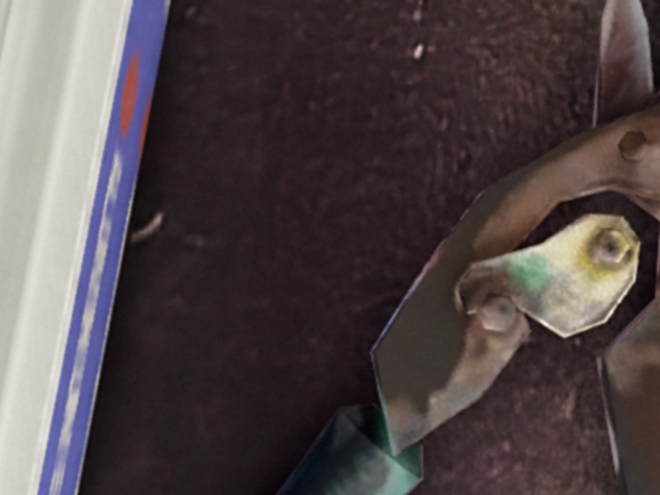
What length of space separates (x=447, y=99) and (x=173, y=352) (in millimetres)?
102

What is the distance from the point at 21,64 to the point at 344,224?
9.5 cm

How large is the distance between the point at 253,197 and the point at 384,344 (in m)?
0.061

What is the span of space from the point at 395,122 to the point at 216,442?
9.9cm

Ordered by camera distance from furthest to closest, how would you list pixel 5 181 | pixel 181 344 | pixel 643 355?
pixel 181 344 > pixel 643 355 > pixel 5 181

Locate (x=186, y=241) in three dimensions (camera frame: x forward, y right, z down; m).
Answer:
(0.288, -0.038, -0.002)

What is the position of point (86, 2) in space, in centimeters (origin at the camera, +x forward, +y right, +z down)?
(24.4, -5.5, -5.5)

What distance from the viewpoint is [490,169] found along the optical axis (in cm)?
29.6

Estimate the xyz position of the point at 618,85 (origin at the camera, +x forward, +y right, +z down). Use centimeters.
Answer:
(27.7, 7.5, -4.2)

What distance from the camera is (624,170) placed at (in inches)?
10.36

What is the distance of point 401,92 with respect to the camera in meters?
0.296

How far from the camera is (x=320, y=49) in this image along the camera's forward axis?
0.296 m

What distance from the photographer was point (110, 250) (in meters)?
0.262

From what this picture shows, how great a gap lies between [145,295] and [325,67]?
0.079 m

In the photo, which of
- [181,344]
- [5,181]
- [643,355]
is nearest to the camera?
[5,181]

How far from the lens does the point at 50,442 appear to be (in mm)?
226

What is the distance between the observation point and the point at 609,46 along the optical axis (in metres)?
0.277

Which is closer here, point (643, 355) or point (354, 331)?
point (643, 355)

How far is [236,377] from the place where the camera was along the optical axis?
284mm

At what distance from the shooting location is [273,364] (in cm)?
28.6

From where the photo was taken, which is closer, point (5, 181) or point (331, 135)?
point (5, 181)

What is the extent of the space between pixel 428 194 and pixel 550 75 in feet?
0.160
